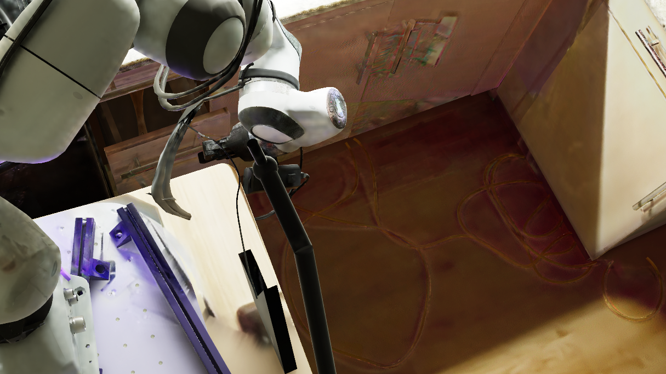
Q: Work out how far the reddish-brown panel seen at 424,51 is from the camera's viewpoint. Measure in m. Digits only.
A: 1.85
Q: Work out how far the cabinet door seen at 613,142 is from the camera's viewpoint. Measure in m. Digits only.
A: 1.84
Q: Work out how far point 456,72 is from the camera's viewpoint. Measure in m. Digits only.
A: 2.06
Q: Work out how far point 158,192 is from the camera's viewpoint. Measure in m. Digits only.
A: 1.12
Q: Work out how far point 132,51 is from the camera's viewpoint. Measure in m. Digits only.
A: 1.31
